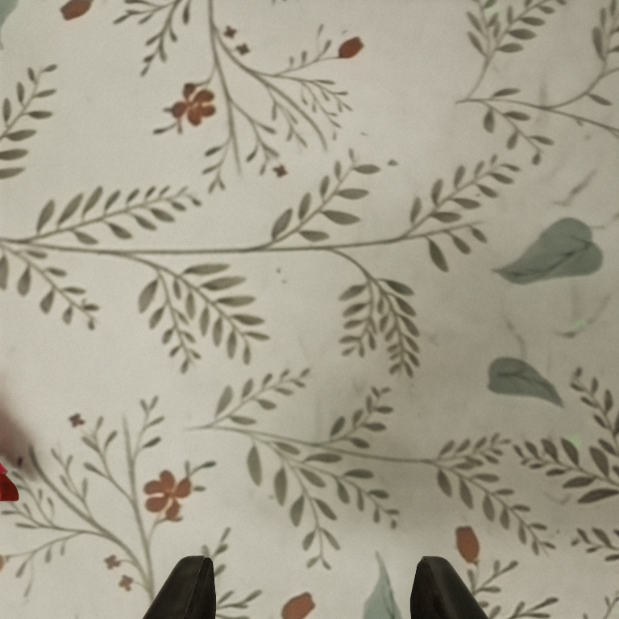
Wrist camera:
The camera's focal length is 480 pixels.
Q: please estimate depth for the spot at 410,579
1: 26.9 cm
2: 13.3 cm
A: 2
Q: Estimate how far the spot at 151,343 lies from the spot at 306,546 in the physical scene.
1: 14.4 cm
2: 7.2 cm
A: 2
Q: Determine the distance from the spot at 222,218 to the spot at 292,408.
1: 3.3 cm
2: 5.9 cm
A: 2
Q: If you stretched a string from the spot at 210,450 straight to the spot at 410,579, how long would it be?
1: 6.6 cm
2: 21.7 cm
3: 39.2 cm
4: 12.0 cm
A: 1
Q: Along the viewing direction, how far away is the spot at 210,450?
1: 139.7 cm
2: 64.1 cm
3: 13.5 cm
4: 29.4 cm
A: 3
